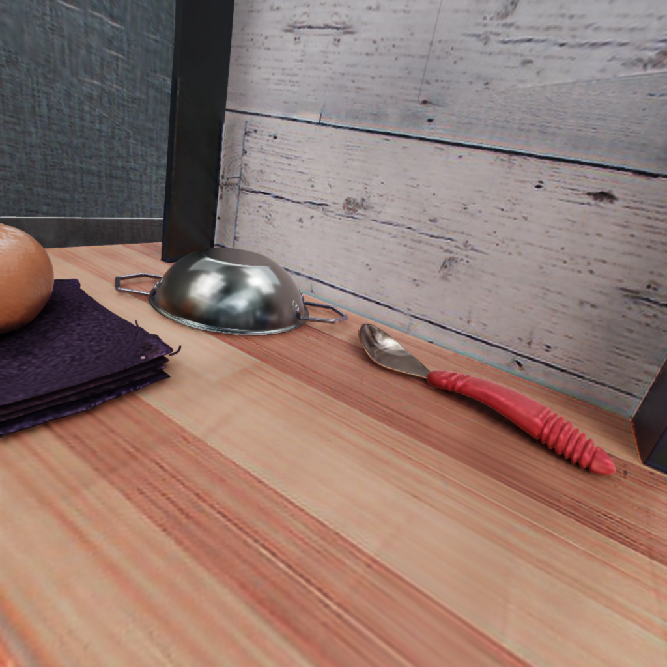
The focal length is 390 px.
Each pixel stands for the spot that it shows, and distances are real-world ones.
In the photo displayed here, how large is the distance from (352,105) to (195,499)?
24.8 centimetres

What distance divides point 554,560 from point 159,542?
0.11 metres

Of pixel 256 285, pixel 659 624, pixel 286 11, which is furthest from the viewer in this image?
pixel 286 11

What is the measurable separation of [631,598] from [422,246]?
0.641 feet

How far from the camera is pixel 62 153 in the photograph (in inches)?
13.32

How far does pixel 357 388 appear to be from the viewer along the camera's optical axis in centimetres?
19.2

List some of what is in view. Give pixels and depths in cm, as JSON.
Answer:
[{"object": "silver metal kadai", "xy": [191, 286], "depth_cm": 22.1}, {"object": "spoon", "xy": [555, 431], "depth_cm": 16.7}]

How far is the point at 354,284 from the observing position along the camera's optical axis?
28.7cm

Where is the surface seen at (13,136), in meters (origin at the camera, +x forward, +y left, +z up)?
(0.307, 0.249, 0.153)

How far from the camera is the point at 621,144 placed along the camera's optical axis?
191 mm

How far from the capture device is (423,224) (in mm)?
251

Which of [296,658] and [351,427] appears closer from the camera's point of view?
[296,658]

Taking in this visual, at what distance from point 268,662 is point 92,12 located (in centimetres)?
44.7

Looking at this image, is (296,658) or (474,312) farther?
(474,312)

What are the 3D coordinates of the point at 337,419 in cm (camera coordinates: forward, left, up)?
(16.6, -0.2, -3.6)

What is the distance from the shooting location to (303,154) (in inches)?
11.17

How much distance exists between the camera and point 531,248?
0.22 m

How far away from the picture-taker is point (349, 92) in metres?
0.26
